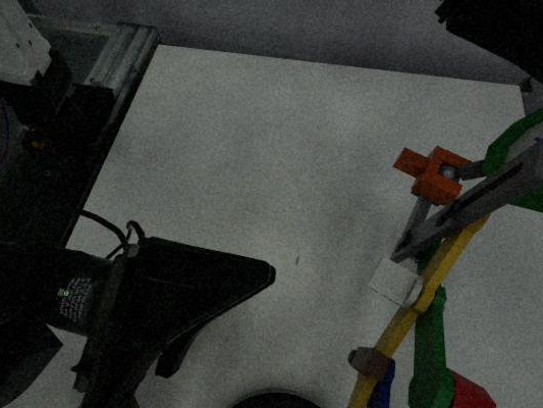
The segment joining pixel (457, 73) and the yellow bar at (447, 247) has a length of 53.0 centimetres.
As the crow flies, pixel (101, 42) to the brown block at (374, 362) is 72.4 centimetres.
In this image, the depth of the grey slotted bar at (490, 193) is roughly 17.8 centimetres.
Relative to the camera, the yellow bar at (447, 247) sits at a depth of 20.9 centimetres.
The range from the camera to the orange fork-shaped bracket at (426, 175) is 28.1 centimetres.
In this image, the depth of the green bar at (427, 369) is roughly 16.6 centimetres.
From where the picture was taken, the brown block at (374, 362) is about 19.2 centimetres away.
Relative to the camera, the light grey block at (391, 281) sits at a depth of 21.7 centimetres.
